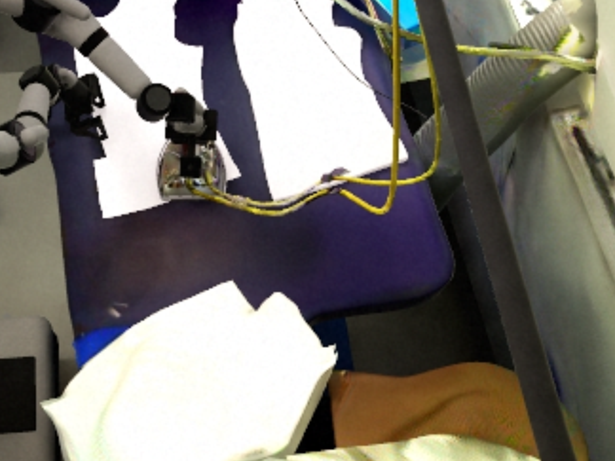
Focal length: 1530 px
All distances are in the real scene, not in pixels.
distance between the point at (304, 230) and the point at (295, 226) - 0.02 metres
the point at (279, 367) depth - 2.76 metres
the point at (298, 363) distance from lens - 2.78 metres
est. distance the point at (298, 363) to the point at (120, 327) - 0.37 metres
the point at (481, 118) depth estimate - 3.19 metres
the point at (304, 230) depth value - 3.08 metres
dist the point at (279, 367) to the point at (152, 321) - 0.29 metres
